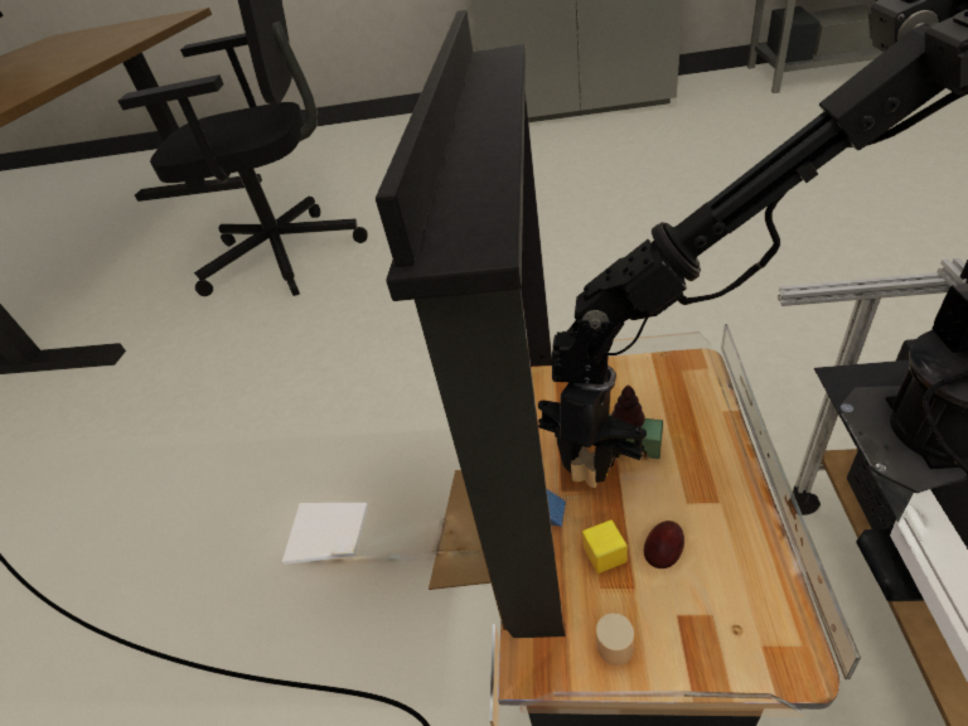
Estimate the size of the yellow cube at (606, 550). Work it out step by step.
Actual span ≈ 4.0 cm
Opposite edges: (594, 525), (615, 567)
Span in the image = √((615 - 594)² + (567 - 525)²) = 47 px
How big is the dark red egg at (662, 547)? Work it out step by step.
Actual span ≈ 4.5 cm
Opposite edges: (653, 566), (675, 523)
Span in the image = √((675 - 653)² + (566 - 523)²) = 48 px
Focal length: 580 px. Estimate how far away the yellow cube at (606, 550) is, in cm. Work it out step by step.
Distance from the camera = focal length × actual span / span in the image = 580 × 4.0 / 47 = 49.4 cm
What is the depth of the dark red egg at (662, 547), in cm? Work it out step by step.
Distance from the camera = focal length × actual span / span in the image = 580 × 4.5 / 48 = 54.4 cm
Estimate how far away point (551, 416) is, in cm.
52.6
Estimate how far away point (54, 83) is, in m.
1.653
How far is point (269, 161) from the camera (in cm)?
177.2
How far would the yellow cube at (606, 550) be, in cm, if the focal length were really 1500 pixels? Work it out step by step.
Distance from the camera = focal length × actual span / span in the image = 1500 × 4.0 / 47 = 127.7 cm
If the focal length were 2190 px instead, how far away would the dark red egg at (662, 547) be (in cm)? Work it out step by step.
Distance from the camera = focal length × actual span / span in the image = 2190 × 4.5 / 48 = 205.3 cm
